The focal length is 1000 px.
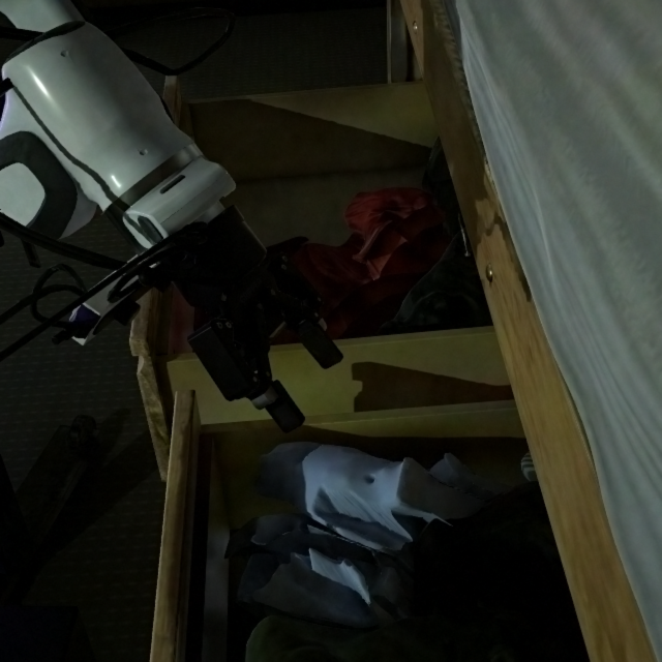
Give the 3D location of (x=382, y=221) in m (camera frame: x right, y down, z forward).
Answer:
(0.061, -0.131, 1.202)

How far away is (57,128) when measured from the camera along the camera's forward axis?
2.392 feet

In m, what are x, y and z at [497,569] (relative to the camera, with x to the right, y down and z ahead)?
(0.129, 0.186, 0.782)

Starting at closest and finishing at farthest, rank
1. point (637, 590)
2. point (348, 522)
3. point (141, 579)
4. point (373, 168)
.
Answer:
point (637, 590) < point (348, 522) < point (373, 168) < point (141, 579)

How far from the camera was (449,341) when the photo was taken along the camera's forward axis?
3.341 ft

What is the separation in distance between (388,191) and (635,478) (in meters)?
0.843

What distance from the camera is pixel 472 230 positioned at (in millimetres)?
885

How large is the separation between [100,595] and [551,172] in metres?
1.314

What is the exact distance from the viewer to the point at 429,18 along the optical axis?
107.4 cm

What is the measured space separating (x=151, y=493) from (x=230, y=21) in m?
1.102

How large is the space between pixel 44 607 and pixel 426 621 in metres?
0.494

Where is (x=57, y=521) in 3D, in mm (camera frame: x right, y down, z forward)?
(-483, 337, 1772)

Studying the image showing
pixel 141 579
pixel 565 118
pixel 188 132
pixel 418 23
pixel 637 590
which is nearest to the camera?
pixel 637 590

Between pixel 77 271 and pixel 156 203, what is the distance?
1744 millimetres

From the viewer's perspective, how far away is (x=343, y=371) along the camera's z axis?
103.3 centimetres

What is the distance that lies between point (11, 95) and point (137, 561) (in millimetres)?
1108

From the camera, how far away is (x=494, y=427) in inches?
36.97

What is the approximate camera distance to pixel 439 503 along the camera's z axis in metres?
0.833

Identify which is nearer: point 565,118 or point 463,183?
point 565,118

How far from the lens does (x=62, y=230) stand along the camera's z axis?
0.796 metres

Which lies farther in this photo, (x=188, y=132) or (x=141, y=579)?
(x=141, y=579)

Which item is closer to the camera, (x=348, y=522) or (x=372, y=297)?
(x=348, y=522)

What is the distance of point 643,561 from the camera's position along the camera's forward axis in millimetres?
464
